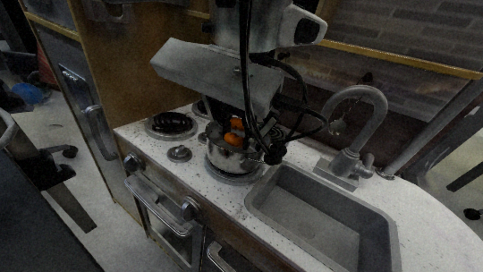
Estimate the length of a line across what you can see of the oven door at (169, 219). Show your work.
Physical size ≈ 29.4 cm
Edges: (128, 176), (202, 255)
Apparent size = √((202 - 128)² + (255 - 176)²) = 108 px
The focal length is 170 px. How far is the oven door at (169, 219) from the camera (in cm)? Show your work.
Distance = focal length · physical size / apparent size = 170 · 29.4 / 108 = 46.3 cm
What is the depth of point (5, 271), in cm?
8.7
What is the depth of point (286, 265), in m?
0.266
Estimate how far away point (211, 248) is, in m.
0.367
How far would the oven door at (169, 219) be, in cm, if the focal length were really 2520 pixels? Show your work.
Distance = focal length · physical size / apparent size = 2520 · 29.4 / 108 = 686.0 cm
